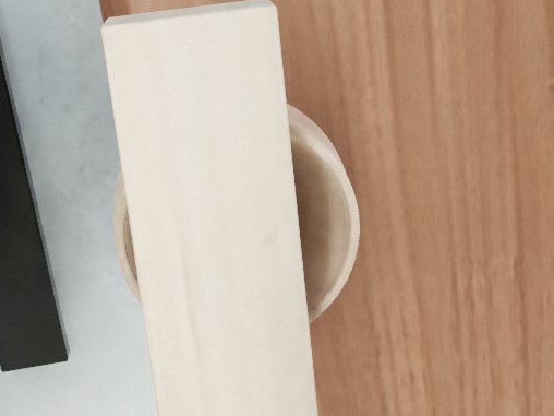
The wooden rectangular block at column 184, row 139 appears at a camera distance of 18 cm.
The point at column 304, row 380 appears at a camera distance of 19 cm.
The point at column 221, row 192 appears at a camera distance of 18 cm.
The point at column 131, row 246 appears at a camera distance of 20 cm.
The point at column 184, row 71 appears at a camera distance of 17 cm.
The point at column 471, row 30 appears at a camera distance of 26 cm.
